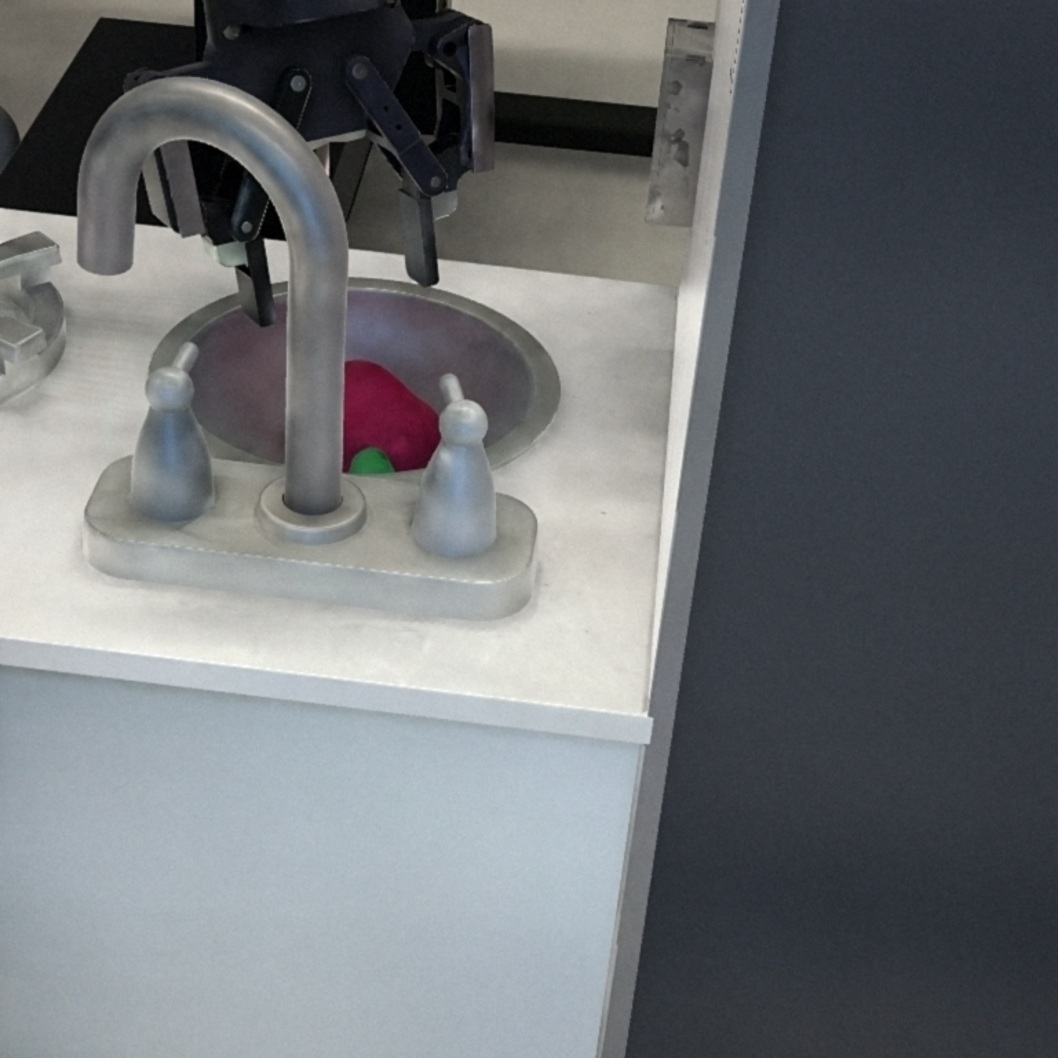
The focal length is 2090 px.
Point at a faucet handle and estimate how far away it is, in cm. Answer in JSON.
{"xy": [464, 525], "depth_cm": 71.6}
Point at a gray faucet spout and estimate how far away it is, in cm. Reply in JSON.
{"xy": [106, 189], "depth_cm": 69.1}
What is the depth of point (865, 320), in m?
0.61
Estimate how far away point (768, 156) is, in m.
0.58
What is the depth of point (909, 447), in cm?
63.1
